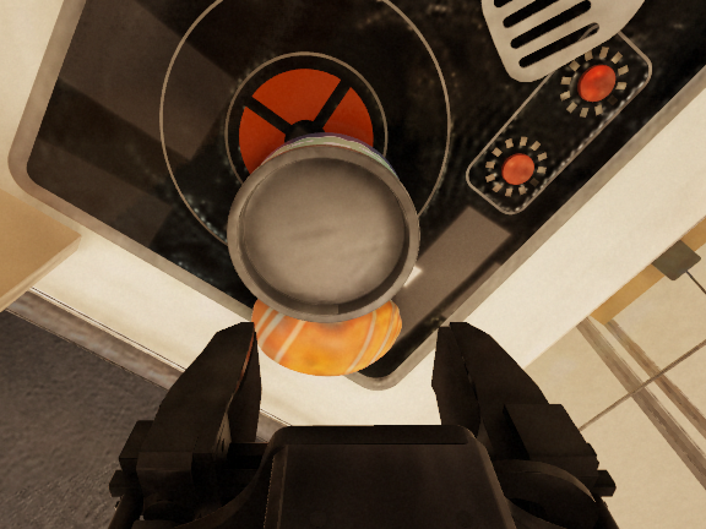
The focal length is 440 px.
<question>What's the grasp width for the round container?
a. 4 centimetres b. 7 centimetres</question>
<answer>b</answer>
<question>Range to the spatula?
a. 6 centimetres b. 1 centimetre c. 13 centimetres d. 3 centimetres</question>
<answer>c</answer>
